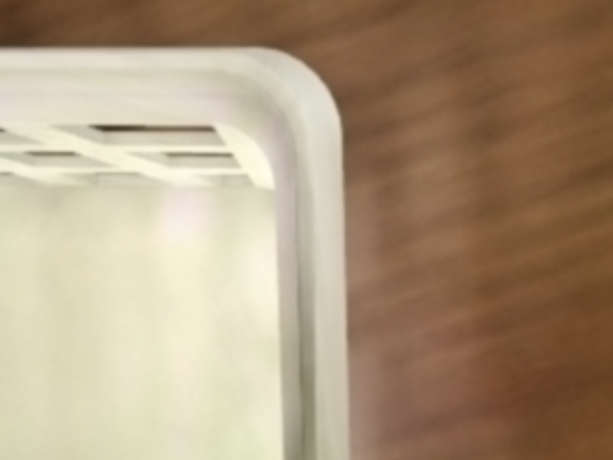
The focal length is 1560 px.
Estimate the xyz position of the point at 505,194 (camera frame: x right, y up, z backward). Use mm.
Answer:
(24, 4, -188)

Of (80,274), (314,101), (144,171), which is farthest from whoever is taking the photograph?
(80,274)

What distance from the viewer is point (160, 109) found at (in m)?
0.139

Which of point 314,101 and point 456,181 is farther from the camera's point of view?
point 456,181

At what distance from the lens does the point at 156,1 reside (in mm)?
197

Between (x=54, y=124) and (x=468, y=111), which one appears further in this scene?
(x=468, y=111)

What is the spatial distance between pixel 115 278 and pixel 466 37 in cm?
5.5

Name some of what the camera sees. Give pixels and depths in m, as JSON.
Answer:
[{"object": "white plastic basket", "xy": [39, 319], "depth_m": 0.206}]

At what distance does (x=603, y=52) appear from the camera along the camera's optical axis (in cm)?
18.2

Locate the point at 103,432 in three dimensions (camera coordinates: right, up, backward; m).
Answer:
(-0.026, -0.026, -0.206)

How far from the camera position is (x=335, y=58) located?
19.1 cm

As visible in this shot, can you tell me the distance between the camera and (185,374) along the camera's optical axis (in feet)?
0.662

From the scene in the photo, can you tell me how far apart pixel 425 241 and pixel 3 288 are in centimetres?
5.7

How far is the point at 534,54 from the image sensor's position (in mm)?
184

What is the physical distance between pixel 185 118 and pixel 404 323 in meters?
0.063

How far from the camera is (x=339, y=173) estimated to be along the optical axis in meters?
0.133

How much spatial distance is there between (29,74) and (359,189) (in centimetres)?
6.1

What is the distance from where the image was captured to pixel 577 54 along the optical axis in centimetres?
18.3
